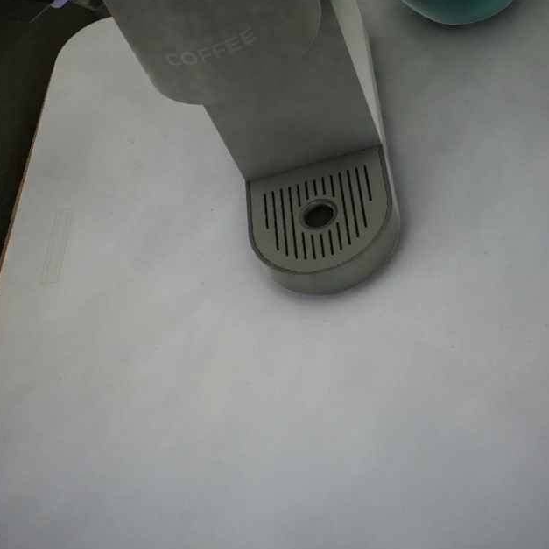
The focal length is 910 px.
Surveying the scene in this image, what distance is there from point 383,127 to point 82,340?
0.934 ft

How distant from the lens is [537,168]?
0.645 metres

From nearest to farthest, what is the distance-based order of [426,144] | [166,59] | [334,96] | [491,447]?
[166,59], [491,447], [334,96], [426,144]

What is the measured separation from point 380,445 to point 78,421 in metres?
0.226

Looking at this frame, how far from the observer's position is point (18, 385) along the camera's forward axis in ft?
2.279

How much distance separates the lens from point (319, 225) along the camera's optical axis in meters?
0.651

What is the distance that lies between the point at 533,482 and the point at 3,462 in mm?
370

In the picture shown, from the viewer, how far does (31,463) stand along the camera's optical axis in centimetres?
64.9

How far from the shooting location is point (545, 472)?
521 millimetres

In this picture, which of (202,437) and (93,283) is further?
(93,283)

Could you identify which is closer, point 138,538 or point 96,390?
point 138,538

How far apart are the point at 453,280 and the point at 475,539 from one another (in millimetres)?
178

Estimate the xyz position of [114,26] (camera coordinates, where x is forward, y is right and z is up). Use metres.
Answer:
(0.928, -0.163, 0.253)

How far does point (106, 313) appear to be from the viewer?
707 mm

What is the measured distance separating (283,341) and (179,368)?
0.079 meters

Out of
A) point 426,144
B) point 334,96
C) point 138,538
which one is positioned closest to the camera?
point 138,538

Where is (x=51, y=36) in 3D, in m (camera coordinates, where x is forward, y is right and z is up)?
(1.073, -0.263, 0.281)

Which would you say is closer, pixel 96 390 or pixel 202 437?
pixel 202 437

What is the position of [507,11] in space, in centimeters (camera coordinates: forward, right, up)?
(74.6, 19.1, 21.5)

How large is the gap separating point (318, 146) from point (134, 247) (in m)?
0.176

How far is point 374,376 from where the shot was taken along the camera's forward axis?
0.595 m

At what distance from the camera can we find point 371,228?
62.7 cm

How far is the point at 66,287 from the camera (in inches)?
29.04
